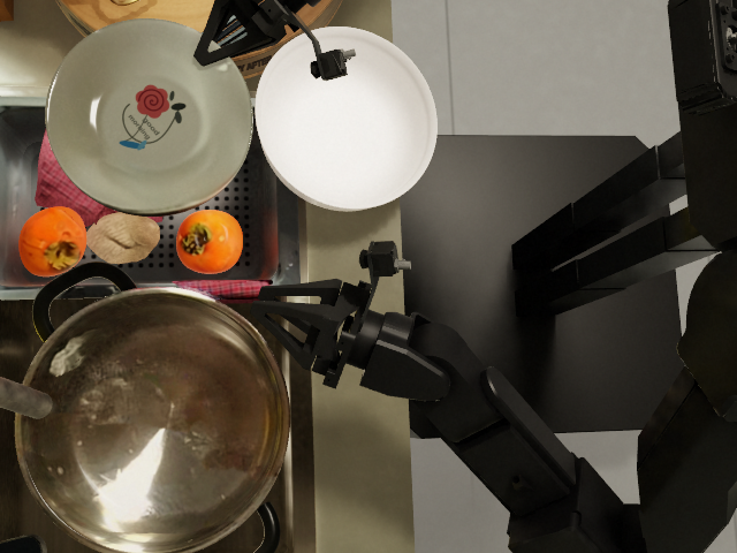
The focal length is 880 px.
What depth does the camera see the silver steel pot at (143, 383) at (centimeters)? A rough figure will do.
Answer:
112cm
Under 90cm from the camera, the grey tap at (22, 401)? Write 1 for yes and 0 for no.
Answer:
1
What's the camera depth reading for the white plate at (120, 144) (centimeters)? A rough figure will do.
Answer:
87cm
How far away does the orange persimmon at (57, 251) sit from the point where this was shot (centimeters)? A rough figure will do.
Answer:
105cm
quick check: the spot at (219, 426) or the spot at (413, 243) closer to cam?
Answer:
the spot at (219, 426)
